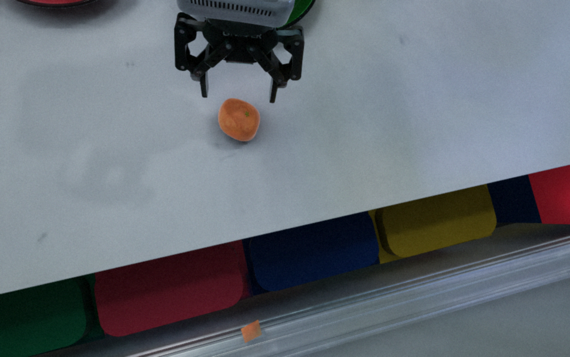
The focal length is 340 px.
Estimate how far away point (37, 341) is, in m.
0.631
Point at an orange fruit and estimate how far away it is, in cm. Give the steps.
Position in the image: (243, 115)
Opposite edges: (218, 111), (258, 127)
Apparent size = √((258 − 218)² + (127 − 111)²) = 43 px
True size ≈ 6.0 cm
Depth = focal length × true size / apparent size = 340 × 6.0 / 43 = 47.4 cm
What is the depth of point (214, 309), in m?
0.683
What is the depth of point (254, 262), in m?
0.706
